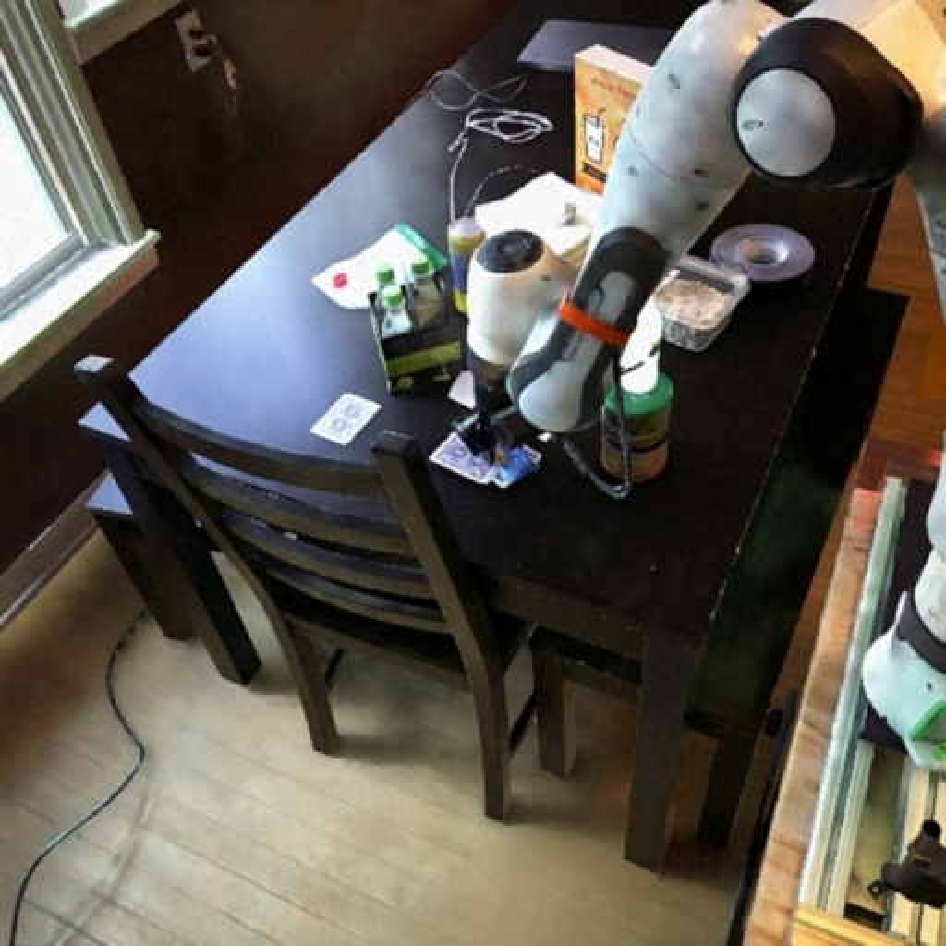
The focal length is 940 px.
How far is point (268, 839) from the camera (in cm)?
170.3
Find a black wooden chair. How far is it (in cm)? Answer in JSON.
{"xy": [337, 601], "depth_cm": 134.2}
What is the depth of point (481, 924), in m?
1.573
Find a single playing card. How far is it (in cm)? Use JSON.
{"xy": [355, 416], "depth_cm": 135.0}
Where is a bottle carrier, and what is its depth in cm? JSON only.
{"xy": [424, 348], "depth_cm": 132.9}
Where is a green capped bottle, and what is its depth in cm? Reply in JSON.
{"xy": [422, 298], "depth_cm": 134.8}
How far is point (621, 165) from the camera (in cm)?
77.1
